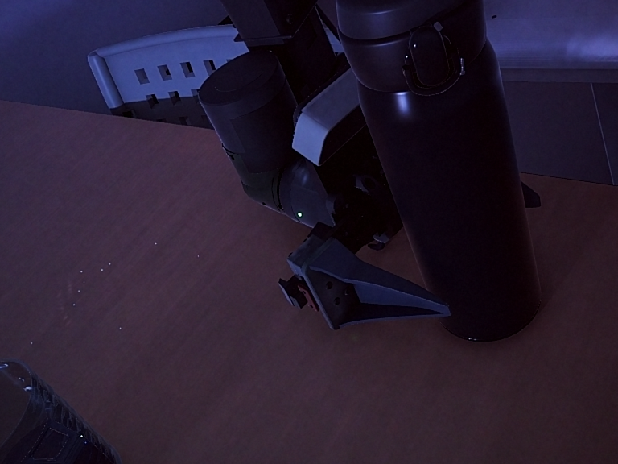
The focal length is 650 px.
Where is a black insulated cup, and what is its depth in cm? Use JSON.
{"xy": [418, 110], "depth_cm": 28.1}
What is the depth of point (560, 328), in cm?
37.9
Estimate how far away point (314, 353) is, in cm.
43.1
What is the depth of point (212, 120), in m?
0.444
